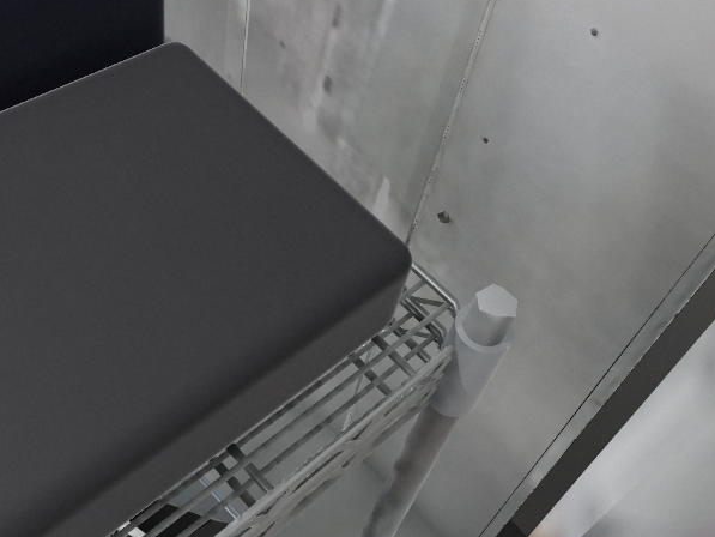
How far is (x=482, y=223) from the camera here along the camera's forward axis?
1383mm

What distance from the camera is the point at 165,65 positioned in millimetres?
482

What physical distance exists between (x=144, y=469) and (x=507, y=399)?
1286mm

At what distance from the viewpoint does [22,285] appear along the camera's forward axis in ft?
1.26

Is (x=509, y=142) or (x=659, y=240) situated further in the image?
(x=509, y=142)

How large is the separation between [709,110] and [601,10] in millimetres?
174

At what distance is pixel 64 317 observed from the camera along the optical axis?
1.242 feet

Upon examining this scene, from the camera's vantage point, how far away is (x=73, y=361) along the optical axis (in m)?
0.37

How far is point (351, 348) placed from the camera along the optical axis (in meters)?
0.46

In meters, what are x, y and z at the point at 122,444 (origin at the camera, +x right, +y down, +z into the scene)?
(-0.093, 0.070, 0.350)

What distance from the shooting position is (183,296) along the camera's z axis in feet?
1.29

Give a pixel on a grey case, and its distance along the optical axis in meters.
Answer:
(211, 288), 0.400 meters

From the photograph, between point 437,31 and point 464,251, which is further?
point 464,251

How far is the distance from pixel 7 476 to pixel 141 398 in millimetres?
57

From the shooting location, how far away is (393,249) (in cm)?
43.2

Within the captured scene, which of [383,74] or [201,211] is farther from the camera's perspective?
[383,74]

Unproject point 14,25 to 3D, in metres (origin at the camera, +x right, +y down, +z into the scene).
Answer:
(-0.173, -0.123, 0.447)

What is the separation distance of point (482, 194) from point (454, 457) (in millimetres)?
704
